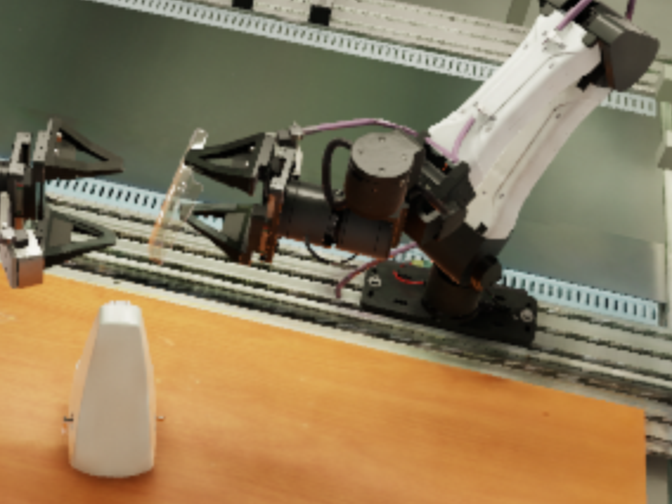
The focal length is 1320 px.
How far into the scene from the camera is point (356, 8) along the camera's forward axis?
6.330 feet

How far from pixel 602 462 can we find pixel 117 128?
721 mm

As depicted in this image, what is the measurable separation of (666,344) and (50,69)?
33.59 inches

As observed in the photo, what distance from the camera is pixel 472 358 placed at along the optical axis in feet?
5.081

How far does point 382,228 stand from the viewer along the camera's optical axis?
4.070 feet

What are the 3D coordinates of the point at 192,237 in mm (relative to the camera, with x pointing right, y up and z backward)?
(-171, 17, -1576)

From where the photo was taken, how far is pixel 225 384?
144.1cm

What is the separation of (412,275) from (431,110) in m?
0.325

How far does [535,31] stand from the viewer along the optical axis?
130.4cm

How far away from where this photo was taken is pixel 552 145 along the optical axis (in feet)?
4.600

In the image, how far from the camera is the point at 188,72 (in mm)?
1787

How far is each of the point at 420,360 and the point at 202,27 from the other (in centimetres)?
62.7

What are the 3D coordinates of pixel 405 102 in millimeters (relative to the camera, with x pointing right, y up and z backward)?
(93, 202, -1814)

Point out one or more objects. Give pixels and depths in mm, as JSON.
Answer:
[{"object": "white metronome", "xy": [95, 446], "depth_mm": 1308}, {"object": "clear plastic metronome cover", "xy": [166, 218], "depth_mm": 1212}]

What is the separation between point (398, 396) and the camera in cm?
147.1
